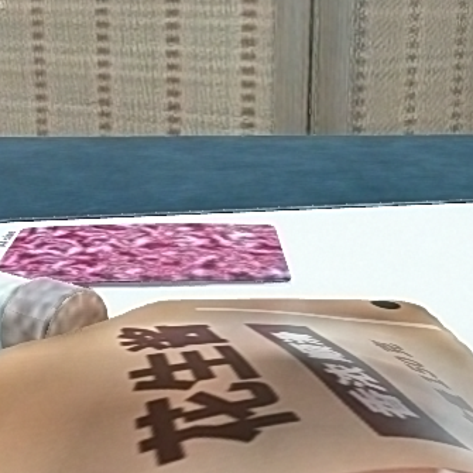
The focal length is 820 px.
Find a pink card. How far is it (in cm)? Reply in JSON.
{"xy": [76, 249], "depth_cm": 25.3}
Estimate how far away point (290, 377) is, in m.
0.119
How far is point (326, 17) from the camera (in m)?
0.582
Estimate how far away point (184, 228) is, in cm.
27.6
